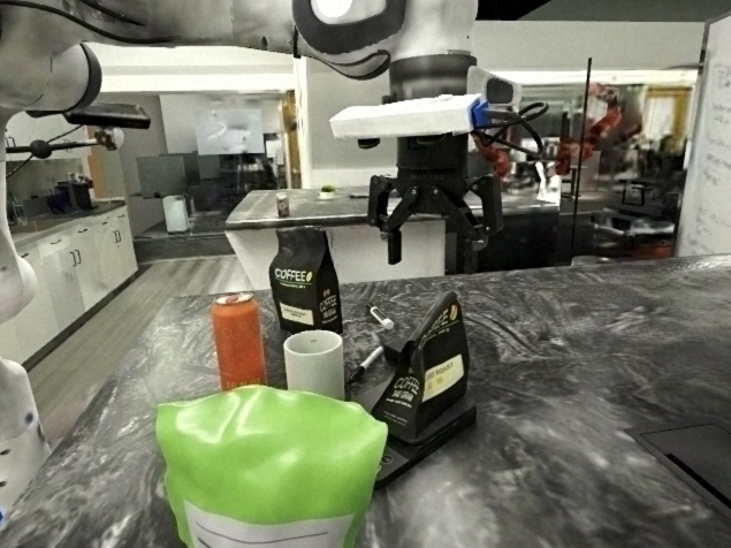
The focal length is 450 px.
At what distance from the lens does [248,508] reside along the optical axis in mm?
279

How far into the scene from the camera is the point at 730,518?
1.403 ft

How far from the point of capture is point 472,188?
44.7 cm

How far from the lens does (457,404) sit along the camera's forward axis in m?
0.580

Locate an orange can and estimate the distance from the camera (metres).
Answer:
[240, 368], 0.621 metres

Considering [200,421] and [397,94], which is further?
[397,94]

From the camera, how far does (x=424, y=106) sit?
0.373 metres

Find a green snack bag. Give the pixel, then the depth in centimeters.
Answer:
[241,482], 28.1 centimeters

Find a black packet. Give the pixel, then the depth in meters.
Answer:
(419,374), 0.500 meters

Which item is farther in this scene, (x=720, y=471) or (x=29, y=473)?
(x=29, y=473)

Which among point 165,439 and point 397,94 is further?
point 397,94

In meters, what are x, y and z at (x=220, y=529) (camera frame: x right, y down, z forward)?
(-0.093, 0.163, 0.285)

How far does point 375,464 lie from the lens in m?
0.278

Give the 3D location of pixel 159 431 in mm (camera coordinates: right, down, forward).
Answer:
(-139, 106, 302)

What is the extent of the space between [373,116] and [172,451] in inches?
11.96

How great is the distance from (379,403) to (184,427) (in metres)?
0.283

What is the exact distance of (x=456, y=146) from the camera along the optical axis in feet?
1.452

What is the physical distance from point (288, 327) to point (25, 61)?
22.51 inches

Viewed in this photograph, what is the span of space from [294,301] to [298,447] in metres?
0.575

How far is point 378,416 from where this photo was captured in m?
0.546

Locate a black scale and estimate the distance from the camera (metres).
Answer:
[411, 453], 0.509 metres
